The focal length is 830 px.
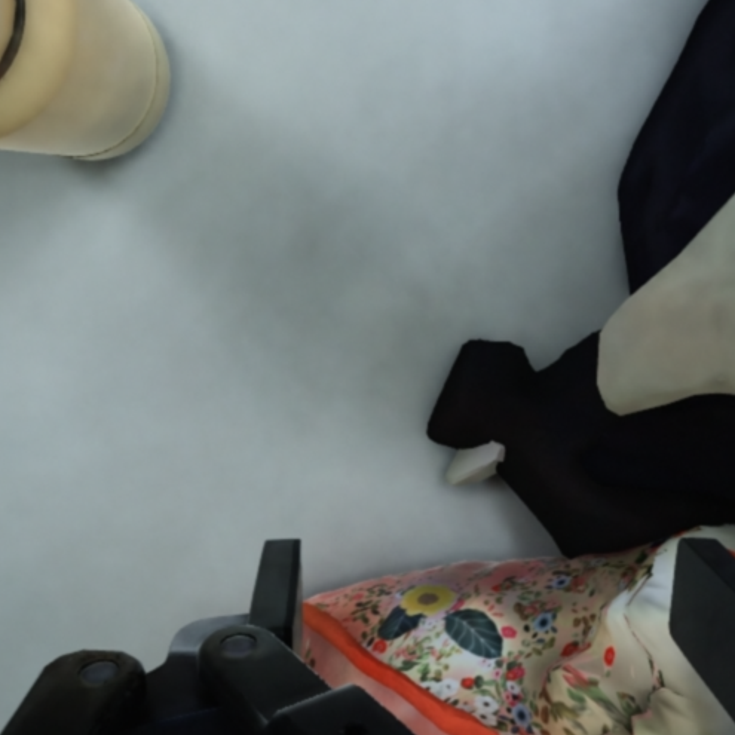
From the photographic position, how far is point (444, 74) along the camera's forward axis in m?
0.487

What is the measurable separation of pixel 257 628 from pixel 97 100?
0.290m

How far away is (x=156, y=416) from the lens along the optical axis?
0.521 metres

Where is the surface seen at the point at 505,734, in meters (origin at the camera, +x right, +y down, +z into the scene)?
(0.069, 0.182, 0.404)

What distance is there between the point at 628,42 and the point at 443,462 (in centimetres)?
27.4

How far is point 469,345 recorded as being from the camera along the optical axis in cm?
51.8

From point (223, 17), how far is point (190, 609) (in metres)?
0.373

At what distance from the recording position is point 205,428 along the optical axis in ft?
1.721

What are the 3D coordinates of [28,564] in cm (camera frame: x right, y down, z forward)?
(-22.6, 13.2, 53.8)

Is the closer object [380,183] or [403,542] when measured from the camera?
[380,183]

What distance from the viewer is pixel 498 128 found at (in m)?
0.495

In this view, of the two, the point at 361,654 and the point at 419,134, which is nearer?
the point at 361,654

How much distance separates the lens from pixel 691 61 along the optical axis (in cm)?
47.8

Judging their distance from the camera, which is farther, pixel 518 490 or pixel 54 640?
pixel 54 640

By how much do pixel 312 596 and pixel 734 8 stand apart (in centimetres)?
42.9

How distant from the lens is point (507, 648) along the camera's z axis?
17.37 inches

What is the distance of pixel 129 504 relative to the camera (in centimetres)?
53.3
